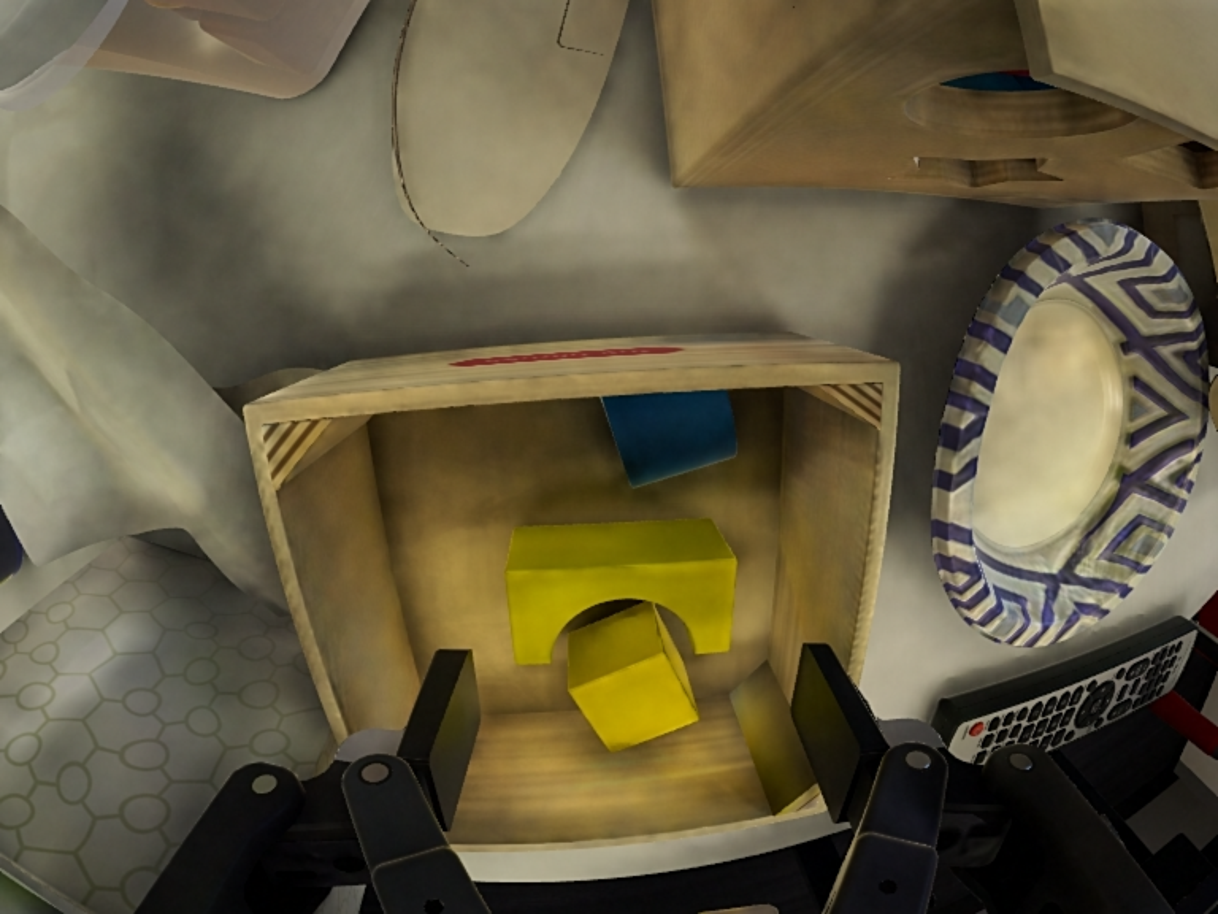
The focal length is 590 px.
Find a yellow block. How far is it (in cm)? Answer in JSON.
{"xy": [641, 559], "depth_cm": 14.9}
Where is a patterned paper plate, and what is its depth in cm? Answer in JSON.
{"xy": [1120, 321], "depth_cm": 15.9}
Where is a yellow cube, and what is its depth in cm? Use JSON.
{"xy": [625, 684], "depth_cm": 15.7}
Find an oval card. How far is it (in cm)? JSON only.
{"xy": [511, 103], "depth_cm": 14.0}
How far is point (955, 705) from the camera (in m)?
0.202
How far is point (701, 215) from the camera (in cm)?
15.4
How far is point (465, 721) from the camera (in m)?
0.111
